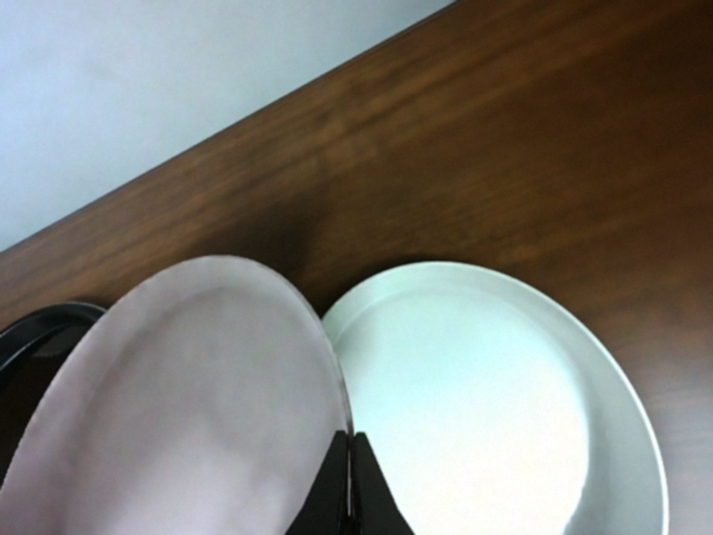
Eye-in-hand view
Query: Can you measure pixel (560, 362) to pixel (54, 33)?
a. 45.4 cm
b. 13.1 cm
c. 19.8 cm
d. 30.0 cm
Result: a. 45.4 cm
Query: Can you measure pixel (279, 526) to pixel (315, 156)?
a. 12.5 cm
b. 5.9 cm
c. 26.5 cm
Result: c. 26.5 cm
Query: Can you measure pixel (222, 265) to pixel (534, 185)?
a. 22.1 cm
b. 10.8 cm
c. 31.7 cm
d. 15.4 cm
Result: a. 22.1 cm
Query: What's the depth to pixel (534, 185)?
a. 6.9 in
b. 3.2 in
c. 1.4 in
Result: a. 6.9 in
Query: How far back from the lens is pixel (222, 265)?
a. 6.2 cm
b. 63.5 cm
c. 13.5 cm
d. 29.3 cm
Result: c. 13.5 cm
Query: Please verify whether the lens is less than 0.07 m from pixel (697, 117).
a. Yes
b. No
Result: b. No
